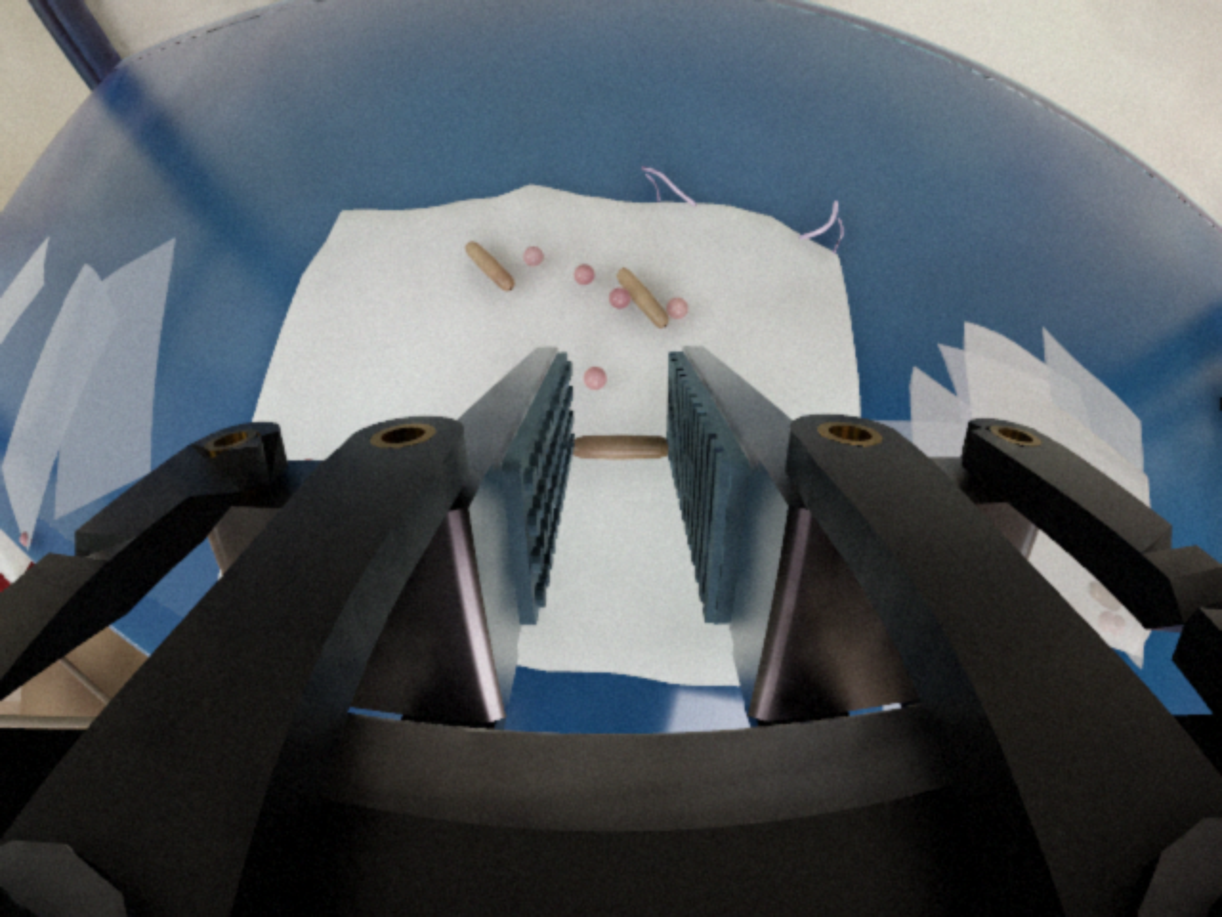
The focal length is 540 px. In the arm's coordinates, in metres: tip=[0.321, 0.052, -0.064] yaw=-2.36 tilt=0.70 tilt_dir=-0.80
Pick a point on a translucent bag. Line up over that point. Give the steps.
Translucent bag: at (84, 329)
Going straight down, the gripper lands at: (619, 444)
Error right in the image: about -0.224 m
Error up in the image: about 0.052 m
Image right, in the arm's axes = (cos(yaw), sin(yaw)) = (cos(-2.36), sin(-2.36)) = (-0.710, -0.704)
Image up, in the arm's axes = (-sin(yaw), cos(yaw)) = (0.704, -0.710)
Move = error right * image right + error up * image up = -0.224 * (-0.710, -0.704) + 0.052 * (0.704, -0.710) = (0.196, 0.121) m
Target = tip + move = (0.321, 0.052) + (0.196, 0.121) = (0.517, 0.173) m
Length of the move = sqrt(0.196^2 + 0.121^2) = 0.230 m
Already lined up (within 0.02 m)? 0.230 >= 0.02, so no
